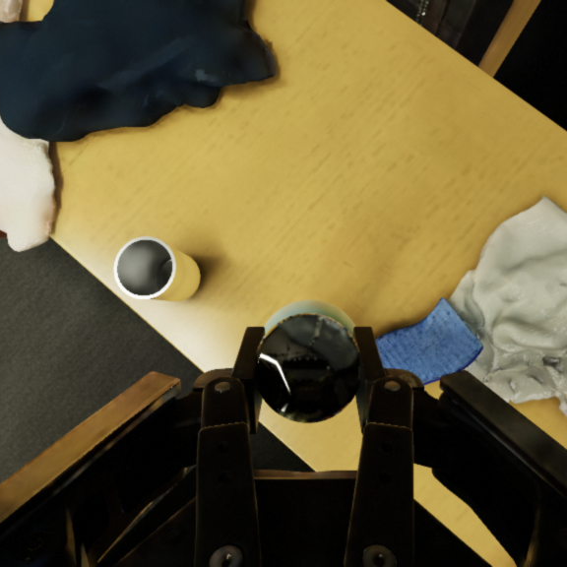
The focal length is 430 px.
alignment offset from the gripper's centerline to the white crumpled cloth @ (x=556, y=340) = Right 8.6 in, down 4.0 in.
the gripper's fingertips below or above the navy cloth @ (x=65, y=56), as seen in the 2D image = Below.
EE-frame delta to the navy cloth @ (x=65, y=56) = Left 9.9 in, up 5.5 in, forward 13.4 in.
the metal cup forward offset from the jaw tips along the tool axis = 11.1 in.
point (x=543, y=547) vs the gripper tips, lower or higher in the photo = Lower.
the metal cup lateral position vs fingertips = Left 6.8 in.
